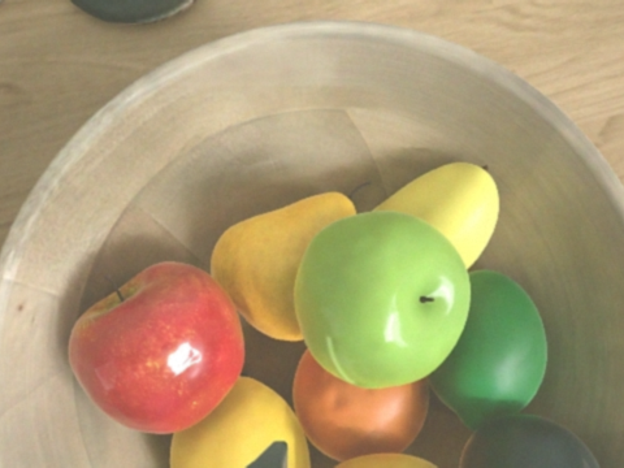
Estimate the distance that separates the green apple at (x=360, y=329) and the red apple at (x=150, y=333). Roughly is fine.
It comes to 9 cm.
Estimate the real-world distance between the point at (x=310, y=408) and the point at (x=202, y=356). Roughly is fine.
Best guess: 7 cm.
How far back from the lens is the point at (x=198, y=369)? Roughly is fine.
Close to 24 cm.
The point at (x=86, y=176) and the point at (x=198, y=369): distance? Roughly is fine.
~11 cm
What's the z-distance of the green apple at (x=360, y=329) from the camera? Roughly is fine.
Somewhere near 22 cm.
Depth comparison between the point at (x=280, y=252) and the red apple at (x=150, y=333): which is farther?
The farther one is the point at (x=280, y=252).
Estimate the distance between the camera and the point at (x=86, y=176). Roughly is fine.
Somewhere near 27 cm.
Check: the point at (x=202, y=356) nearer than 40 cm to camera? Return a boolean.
true
